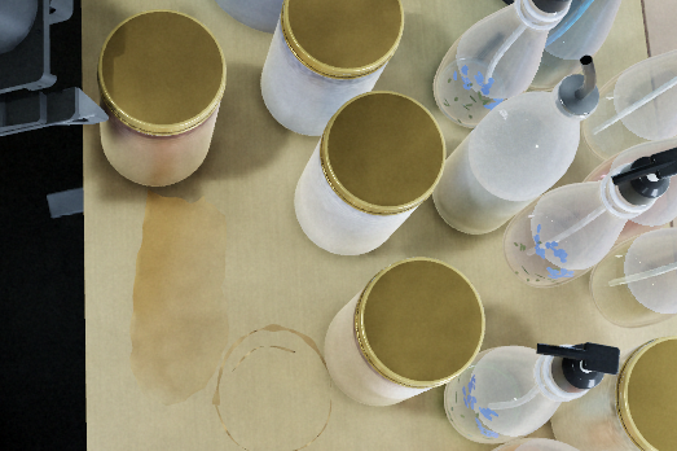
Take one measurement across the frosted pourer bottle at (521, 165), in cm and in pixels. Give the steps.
Real size ≈ 6.9 cm
Opposite edges: (482, 119), (543, 191)
Size in the image = √((543 - 482)² + (191 - 119)²) = 94 px
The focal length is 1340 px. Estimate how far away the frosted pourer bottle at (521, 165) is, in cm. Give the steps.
Distance from the camera = focal length × real size / size in the image = 1340 × 6.9 / 94 = 98.4 cm
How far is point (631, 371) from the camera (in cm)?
93.8
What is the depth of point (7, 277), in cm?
202.0
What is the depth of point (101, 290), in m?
1.054
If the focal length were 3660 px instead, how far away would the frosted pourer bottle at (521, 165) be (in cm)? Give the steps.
Distance from the camera = focal length × real size / size in the image = 3660 × 6.9 / 94 = 268.7 cm
